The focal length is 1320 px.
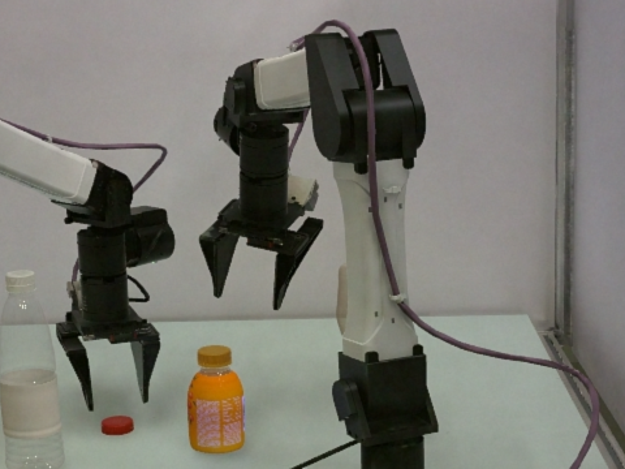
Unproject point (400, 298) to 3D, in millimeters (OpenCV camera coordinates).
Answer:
(85, 62, 1271)

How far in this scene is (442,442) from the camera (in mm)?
1540

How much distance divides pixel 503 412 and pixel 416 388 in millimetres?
374

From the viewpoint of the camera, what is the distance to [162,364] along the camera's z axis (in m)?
1.878

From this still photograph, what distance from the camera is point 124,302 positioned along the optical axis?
62.86 inches

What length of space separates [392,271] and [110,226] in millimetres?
426

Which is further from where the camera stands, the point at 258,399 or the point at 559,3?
the point at 559,3

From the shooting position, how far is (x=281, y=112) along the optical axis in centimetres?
152.4

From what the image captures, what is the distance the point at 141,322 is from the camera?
5.208 feet

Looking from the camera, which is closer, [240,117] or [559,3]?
[240,117]

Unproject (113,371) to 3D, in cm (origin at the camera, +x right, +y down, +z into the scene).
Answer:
(-27.9, 19.3, 184.8)

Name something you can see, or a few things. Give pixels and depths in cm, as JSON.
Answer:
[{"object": "red bottle cap", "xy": [111, 424], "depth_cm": 159.7}, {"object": "clear bottle", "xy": [26, 360], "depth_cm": 143.1}, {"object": "orange bottle cap", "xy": [214, 352], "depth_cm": 150.1}, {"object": "white bottle cap", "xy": [25, 284], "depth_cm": 143.2}]

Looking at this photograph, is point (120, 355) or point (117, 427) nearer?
point (117, 427)

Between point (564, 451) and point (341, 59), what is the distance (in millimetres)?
543

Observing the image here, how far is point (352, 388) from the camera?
128.6cm

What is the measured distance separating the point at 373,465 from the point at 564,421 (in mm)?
395

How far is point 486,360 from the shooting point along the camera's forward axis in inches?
73.02

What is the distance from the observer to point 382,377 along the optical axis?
1277 mm
